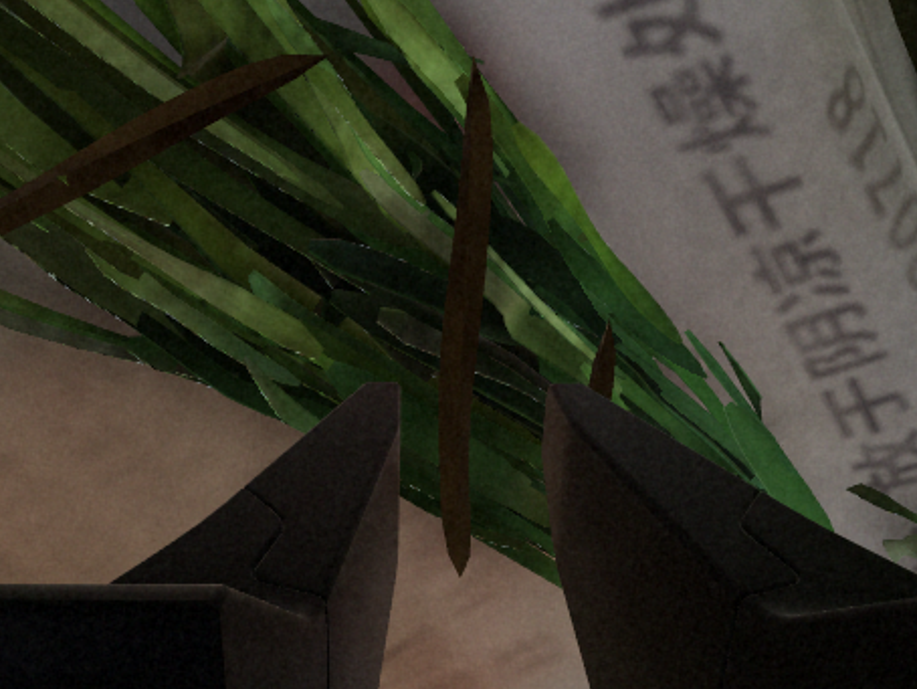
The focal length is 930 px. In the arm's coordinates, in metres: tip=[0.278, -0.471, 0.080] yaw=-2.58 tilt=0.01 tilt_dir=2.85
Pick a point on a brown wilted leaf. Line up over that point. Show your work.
Brown wilted leaf: pixel (453, 439)
Going straight down, the gripper lands at: (460, 350)
Offset right in the image ≈ -0.001 m
Offset up in the image ≈ -0.015 m
Image right, in the arm's axes = (cos(yaw), sin(yaw)) = (cos(-2.58), sin(-2.58)) = (-0.846, -0.533)
Image up, in the arm's axes = (-sin(yaw), cos(yaw)) = (0.533, -0.846)
Move = offset right × image right + offset up × image up = -0.001 × (-0.846, -0.533) + (-0.015) × (0.533, -0.846) = (-0.007, 0.013) m
Goal = tip + move = (0.278, -0.471) + (-0.007, 0.013) = (0.271, -0.458) m
Distance to move = √((-0.007)² + 0.013²) = 0.015 m
Already lined up (within 0.02 m)? 0.015 < 0.02, so yes
